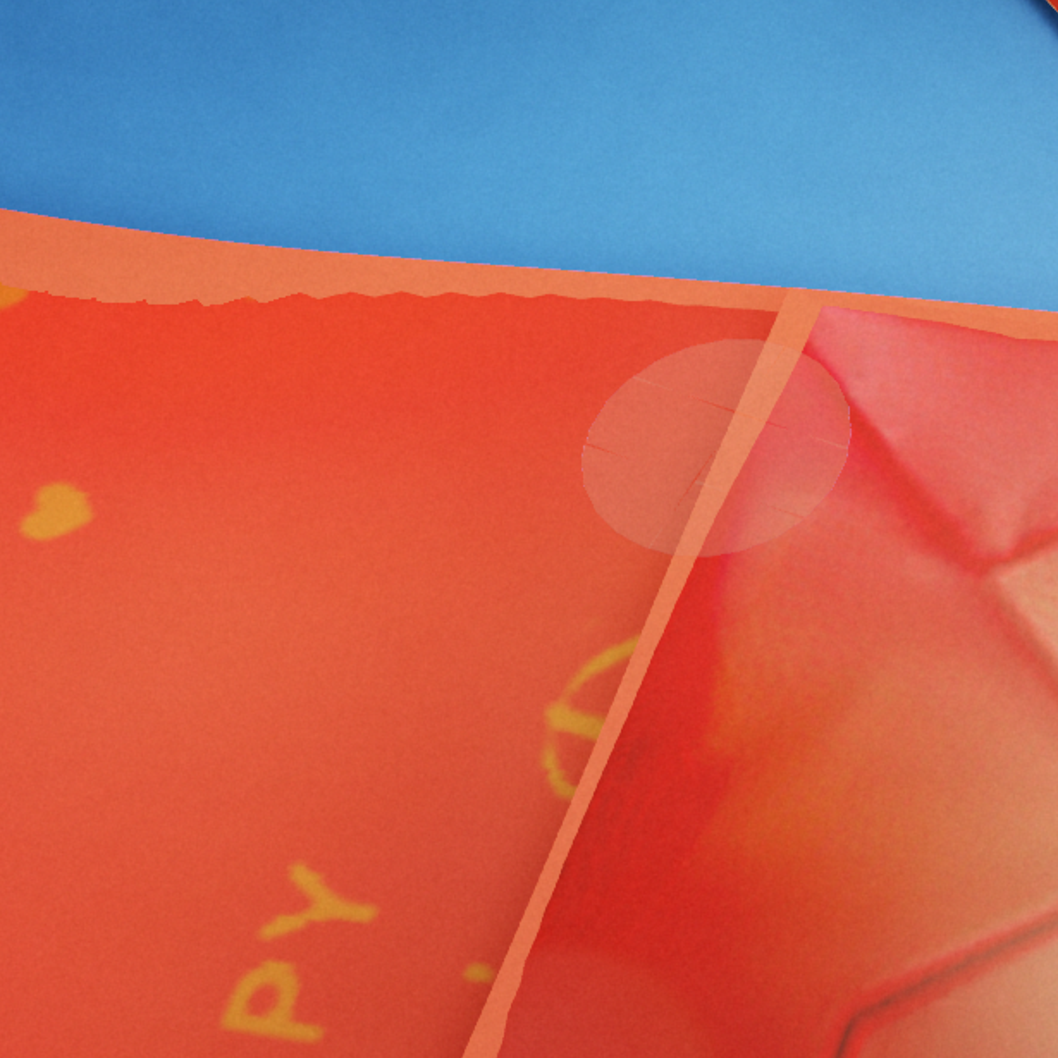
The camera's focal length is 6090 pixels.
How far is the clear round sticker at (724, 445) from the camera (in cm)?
51.5
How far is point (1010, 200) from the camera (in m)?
0.565
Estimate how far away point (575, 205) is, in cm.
57.3
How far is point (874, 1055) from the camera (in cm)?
47.9
